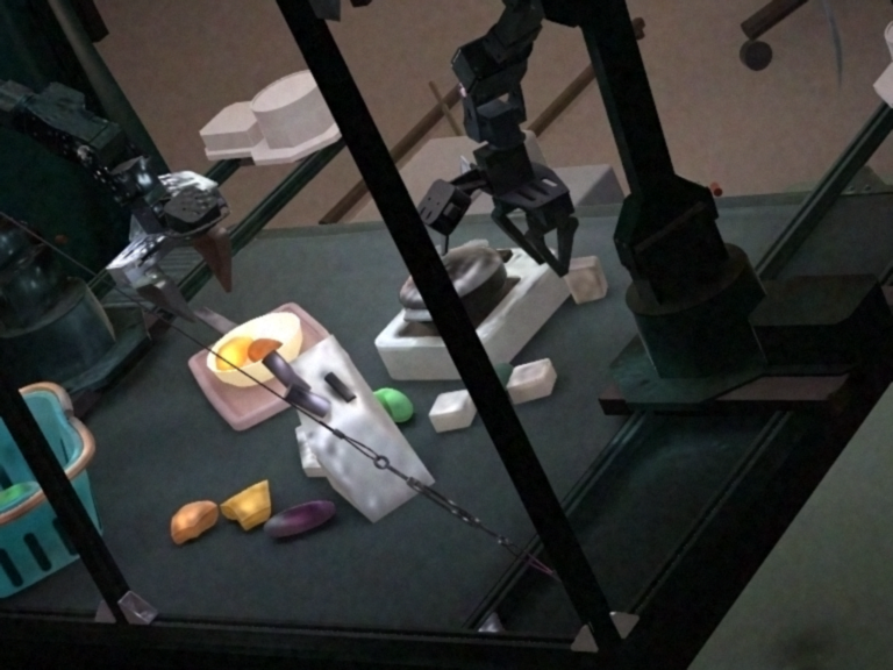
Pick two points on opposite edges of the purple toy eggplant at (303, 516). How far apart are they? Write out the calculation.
True size ≈ 7.6 cm
Opposite edges: (264, 530), (334, 507)
Size in the image = √((334 - 264)² + (530 - 507)²) = 74 px
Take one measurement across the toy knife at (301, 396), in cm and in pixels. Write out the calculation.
True size ≈ 4.6 cm
Opposite edges: (286, 389), (327, 410)
Size in the image = √((327 - 286)² + (410 - 389)²) = 46 px
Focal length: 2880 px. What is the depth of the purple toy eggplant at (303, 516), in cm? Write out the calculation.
Distance = focal length · true size / size in the image = 2880 · 7.6 / 74 = 295.8 cm
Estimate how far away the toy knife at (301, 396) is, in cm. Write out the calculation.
Distance = focal length · true size / size in the image = 2880 · 4.6 / 46 = 288.0 cm
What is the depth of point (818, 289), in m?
2.695
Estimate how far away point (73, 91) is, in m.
3.159
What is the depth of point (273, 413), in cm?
312.1
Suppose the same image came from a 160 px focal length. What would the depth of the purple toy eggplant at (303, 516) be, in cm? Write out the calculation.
Distance = focal length · true size / size in the image = 160 · 7.6 / 74 = 16.4 cm
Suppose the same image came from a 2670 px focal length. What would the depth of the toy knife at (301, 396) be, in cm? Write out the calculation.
Distance = focal length · true size / size in the image = 2670 · 4.6 / 46 = 267.0 cm
